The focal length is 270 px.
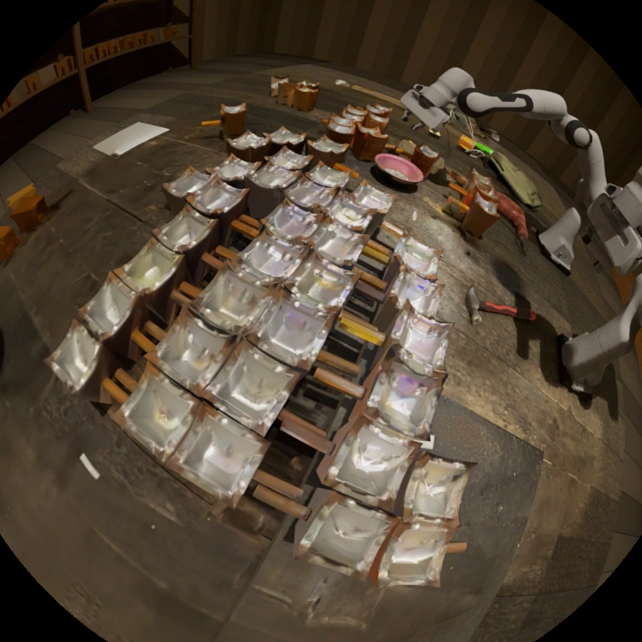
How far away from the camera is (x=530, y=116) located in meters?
0.476

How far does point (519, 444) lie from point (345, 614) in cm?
47.4

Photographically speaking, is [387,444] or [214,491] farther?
[387,444]

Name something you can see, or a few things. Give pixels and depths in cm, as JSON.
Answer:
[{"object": "brown square container", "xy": [368, 140], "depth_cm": 73.3}, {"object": "brown square containers", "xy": [303, 103], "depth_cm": 95.4}]

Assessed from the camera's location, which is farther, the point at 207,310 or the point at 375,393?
the point at 207,310

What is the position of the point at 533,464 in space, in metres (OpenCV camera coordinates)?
(0.477, 0.321, 0.398)

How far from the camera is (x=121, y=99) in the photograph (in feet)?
3.323

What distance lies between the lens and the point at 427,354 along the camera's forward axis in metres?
0.371

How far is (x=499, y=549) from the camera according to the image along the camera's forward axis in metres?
0.302

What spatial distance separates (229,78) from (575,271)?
2514mm

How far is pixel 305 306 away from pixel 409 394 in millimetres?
190

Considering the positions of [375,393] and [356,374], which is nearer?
[375,393]

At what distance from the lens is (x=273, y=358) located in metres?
0.348

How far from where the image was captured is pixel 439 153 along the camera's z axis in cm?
77.3

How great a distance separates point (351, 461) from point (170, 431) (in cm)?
22.8

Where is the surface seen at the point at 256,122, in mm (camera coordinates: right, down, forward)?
(-268, -826, 869)

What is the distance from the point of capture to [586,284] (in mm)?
889

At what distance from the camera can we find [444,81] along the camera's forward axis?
526mm
